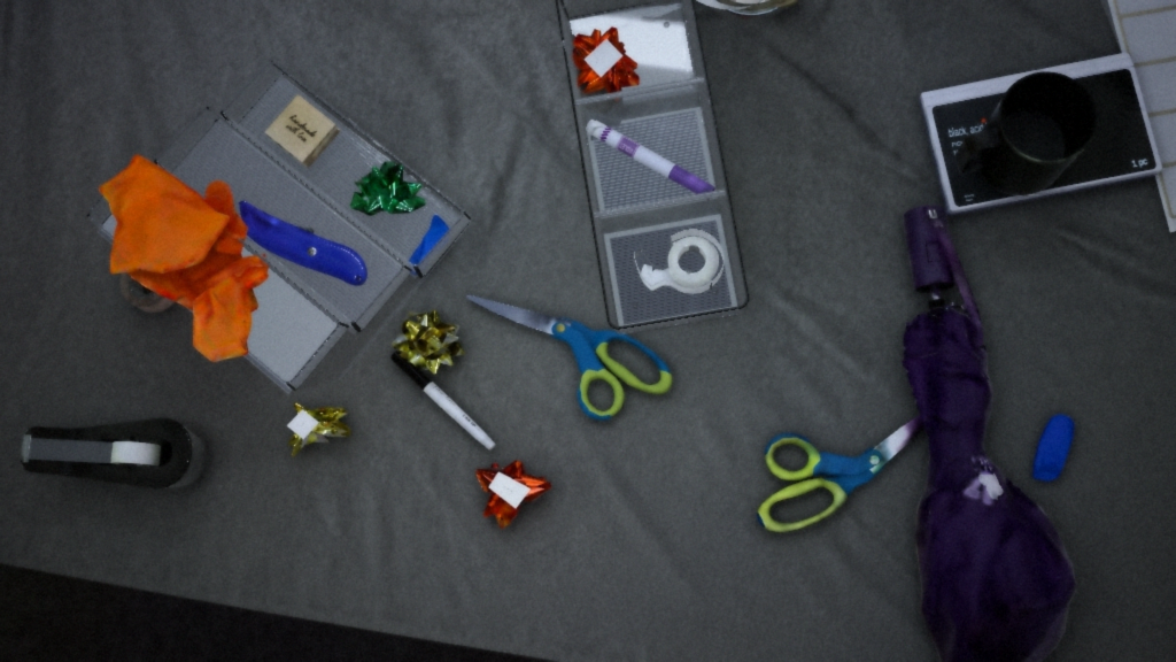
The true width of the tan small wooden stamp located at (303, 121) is 0.05 m.
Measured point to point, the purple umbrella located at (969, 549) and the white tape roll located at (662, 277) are 0.37 m apart.
